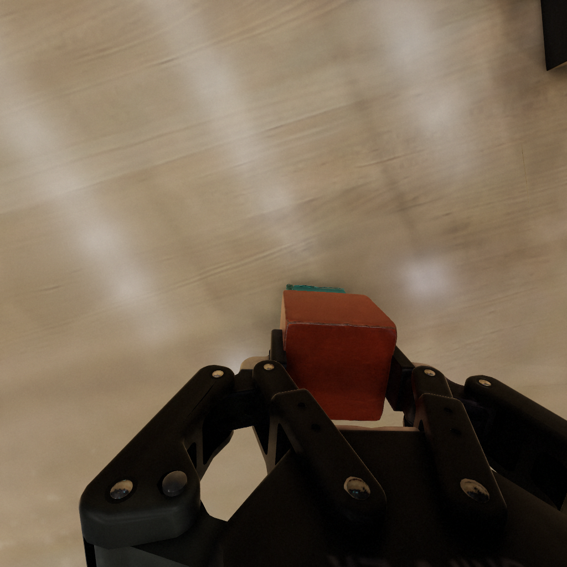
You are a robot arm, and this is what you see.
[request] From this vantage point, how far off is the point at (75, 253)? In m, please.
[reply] Around 0.222 metres.
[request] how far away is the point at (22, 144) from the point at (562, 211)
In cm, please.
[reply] 38.8 centimetres or so.
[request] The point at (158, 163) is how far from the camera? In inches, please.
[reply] Estimated at 8.2 inches.
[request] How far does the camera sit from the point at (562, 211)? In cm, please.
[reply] Around 22.3 centimetres.
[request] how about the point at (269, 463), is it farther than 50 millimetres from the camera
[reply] Yes.
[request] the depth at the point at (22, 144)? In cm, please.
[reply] It's about 20.3 centimetres away.
